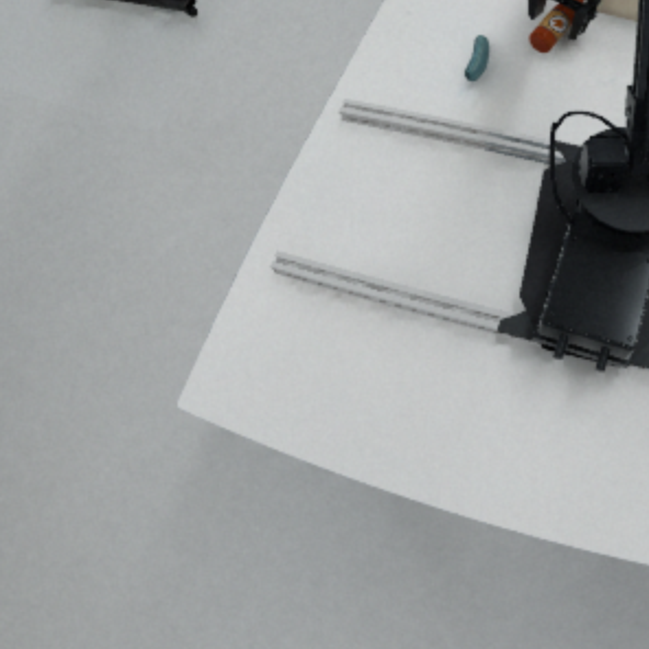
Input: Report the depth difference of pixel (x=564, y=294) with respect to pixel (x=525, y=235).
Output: -111 mm
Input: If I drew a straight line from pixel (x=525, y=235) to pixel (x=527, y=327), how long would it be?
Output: 112 mm
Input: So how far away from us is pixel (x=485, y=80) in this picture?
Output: 735 mm
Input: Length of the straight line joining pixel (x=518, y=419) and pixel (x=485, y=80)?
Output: 411 mm
